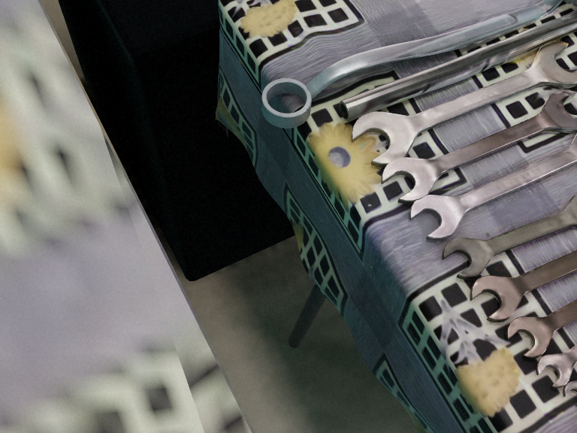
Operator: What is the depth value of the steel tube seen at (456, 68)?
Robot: Roughly 23.8 in
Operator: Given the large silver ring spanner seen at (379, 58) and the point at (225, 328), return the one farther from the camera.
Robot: The point at (225, 328)
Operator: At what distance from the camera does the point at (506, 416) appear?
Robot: Roughly 19.1 in
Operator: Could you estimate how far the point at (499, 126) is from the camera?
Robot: Roughly 23.5 in
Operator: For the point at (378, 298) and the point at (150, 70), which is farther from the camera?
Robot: The point at (150, 70)
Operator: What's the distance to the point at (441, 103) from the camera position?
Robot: Roughly 23.9 in
